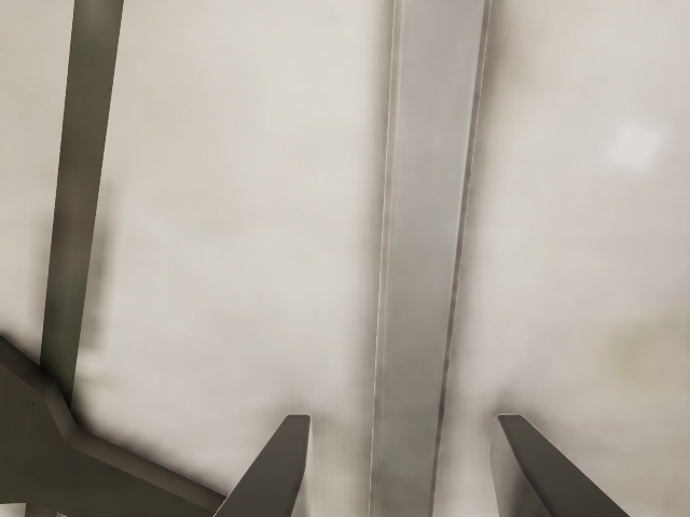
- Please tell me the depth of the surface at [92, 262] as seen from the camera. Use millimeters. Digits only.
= 90
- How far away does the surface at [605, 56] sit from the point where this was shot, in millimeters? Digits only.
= 76
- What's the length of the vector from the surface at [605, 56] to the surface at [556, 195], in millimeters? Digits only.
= 19
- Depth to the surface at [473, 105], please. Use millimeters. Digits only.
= 74
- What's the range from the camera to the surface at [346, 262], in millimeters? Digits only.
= 90
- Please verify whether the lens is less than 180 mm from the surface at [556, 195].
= yes
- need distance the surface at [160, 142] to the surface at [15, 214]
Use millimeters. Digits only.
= 25
